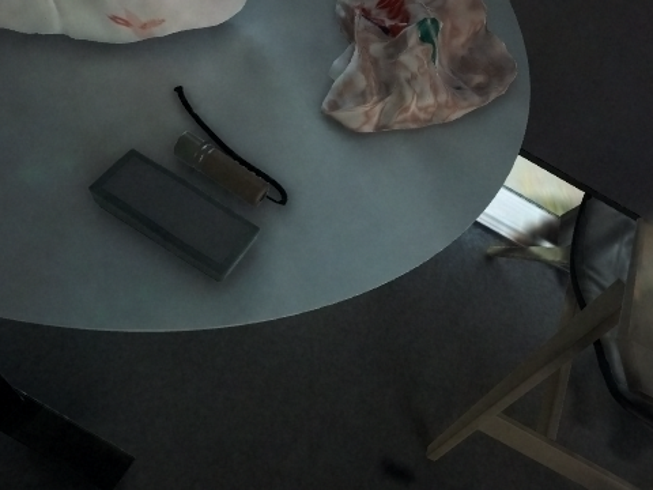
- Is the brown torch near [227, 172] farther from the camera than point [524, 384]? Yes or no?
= no
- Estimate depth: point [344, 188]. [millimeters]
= 407
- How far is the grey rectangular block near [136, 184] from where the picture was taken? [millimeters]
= 305
